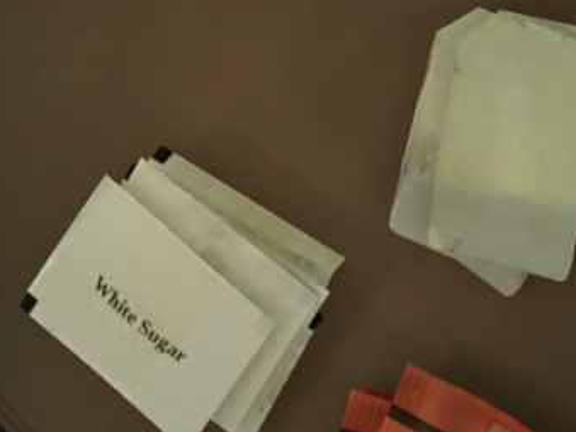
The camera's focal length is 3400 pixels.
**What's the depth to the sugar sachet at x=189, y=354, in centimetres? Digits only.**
83.6

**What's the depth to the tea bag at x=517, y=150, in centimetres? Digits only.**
80.9

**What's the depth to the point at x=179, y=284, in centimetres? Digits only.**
83.4

